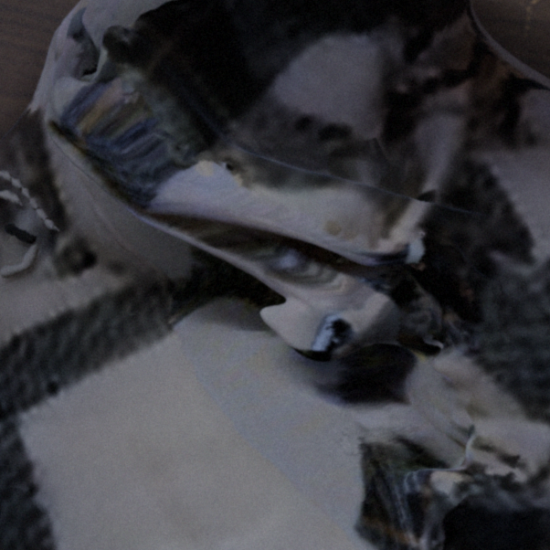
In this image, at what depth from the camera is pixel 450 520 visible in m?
1.080

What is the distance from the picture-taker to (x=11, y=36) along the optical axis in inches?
49.55

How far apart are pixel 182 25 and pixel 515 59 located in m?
0.144

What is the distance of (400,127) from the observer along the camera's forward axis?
111.4cm

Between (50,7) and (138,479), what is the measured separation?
0.836ft

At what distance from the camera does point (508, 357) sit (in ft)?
3.483

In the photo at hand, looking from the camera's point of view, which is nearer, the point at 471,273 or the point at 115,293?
the point at 471,273

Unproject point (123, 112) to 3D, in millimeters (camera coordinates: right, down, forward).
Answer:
(-46, -49, 1037)

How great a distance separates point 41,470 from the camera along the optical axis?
108.3 centimetres

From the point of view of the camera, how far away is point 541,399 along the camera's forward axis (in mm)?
1073

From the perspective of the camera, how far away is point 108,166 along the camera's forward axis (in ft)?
3.398

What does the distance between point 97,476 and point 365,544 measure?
0.286ft

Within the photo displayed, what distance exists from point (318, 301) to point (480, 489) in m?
0.079

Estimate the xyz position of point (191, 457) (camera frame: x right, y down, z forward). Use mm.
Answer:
(-26, 58, 1078)

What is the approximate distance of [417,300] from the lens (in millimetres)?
1067

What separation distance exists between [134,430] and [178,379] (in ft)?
0.076

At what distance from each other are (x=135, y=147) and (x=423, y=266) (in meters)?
0.099

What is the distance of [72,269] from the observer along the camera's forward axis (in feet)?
3.739

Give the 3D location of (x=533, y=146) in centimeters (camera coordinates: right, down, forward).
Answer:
(8.4, -4.2, 111.4)

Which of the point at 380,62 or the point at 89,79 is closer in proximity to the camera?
the point at 89,79
